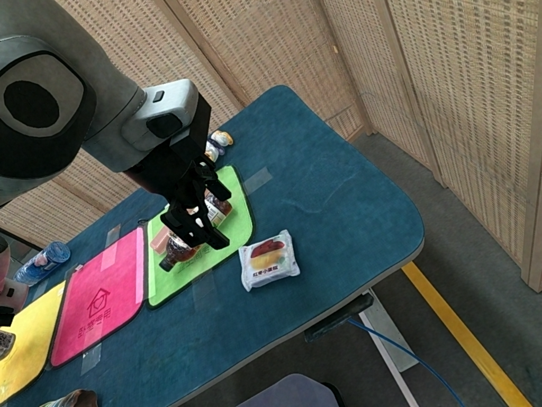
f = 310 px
The water bottle at (31, 276) and the white snack packet at (278, 251) differ in depth, and the closer of them is the white snack packet.
In this image, the depth of pixel (157, 296) is roughly 65.5 cm.
Compared with the pink cloth at (105, 310), pixel (299, 23) is farther from the lens by 52.9 cm.
The z-distance from the camera to pixel (40, 10) is 24.5 cm.
Between pixel (378, 54) and pixel (29, 48), the greater distance from the camera belongs to pixel (378, 54).
